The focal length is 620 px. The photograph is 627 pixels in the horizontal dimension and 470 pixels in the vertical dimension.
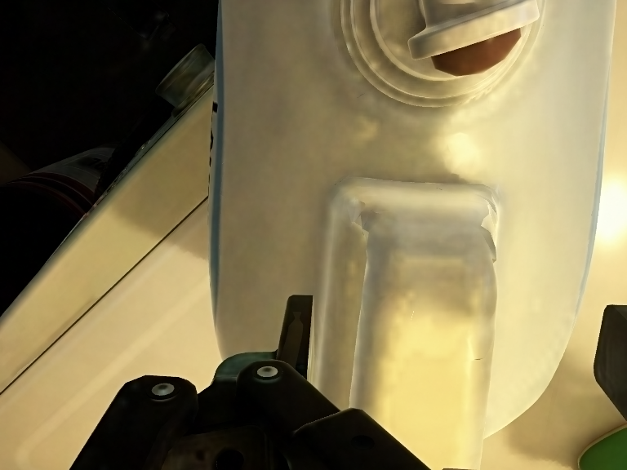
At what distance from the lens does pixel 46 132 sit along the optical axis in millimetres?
1462

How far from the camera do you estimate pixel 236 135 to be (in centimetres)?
23.0

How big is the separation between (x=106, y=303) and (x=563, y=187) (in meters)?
0.33

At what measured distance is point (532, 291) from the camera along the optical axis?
229mm

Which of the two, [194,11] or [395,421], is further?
[194,11]

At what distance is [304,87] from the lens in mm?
207

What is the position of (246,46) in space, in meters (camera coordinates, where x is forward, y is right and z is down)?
(0.222, -0.024, -0.068)

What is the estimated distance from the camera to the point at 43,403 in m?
0.47

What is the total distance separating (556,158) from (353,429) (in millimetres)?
156

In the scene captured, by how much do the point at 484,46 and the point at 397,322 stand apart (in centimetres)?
6.9

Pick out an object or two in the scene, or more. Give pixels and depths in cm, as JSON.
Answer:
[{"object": "washer dial", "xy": [202, 68], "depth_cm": 45.0}]

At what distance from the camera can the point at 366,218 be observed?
0.18m

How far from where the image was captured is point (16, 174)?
150.2 centimetres

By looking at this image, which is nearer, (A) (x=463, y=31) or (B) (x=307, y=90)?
(A) (x=463, y=31)

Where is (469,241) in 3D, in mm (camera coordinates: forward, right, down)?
(161, 41, 2)

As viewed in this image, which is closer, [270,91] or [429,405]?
[429,405]

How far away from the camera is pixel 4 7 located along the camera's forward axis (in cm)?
138.1

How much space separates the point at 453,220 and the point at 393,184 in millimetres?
38
